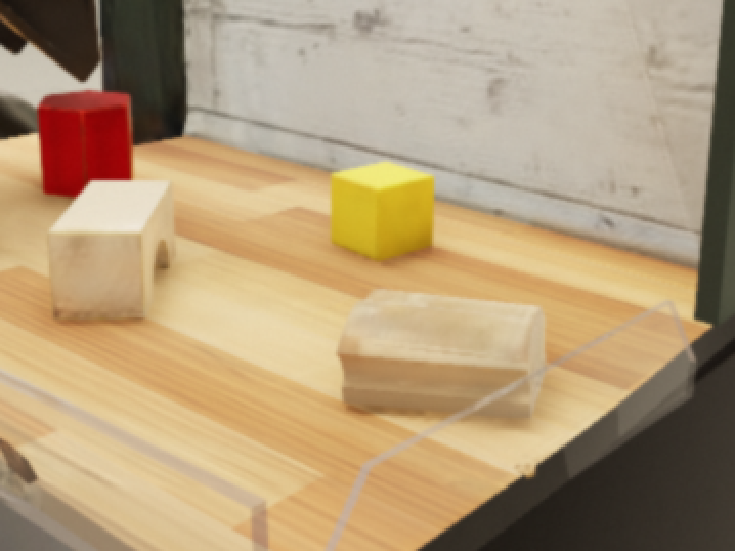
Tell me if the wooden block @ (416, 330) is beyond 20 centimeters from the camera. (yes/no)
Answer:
yes
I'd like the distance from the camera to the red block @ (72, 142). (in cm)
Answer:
49.3 centimeters
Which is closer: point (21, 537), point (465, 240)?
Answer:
point (21, 537)
